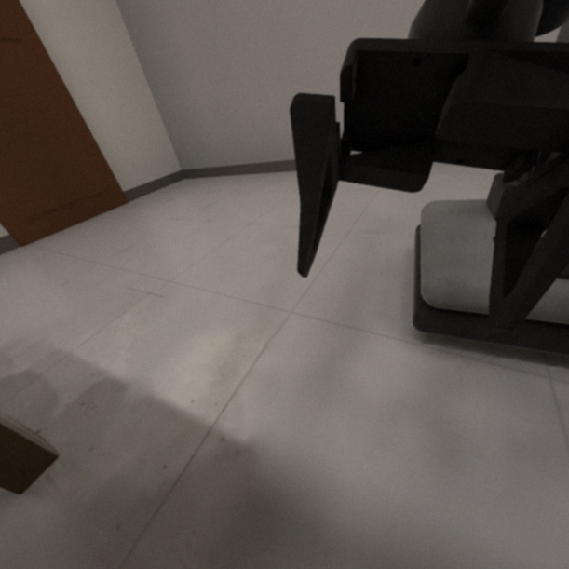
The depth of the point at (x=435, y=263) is 52.7cm.
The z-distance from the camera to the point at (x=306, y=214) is 11.7cm.
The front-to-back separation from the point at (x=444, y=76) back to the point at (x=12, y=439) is 34.9cm.
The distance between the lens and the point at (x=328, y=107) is 10.4cm.
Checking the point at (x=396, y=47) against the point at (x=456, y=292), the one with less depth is the point at (x=396, y=47).
